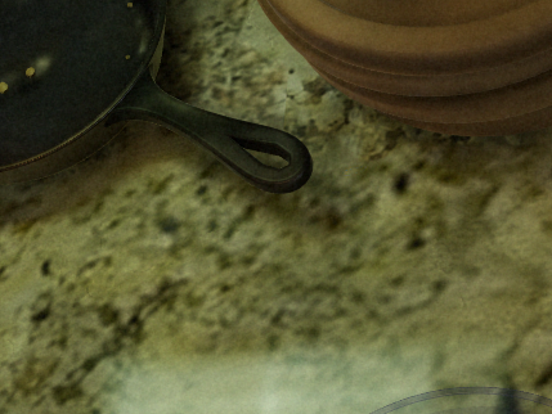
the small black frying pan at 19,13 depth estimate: 819 mm.
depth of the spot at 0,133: 782 mm.
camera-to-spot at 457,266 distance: 676 mm.
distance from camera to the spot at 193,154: 747 mm.
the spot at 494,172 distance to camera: 694 mm.
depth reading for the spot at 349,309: 680 mm.
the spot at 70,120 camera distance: 773 mm.
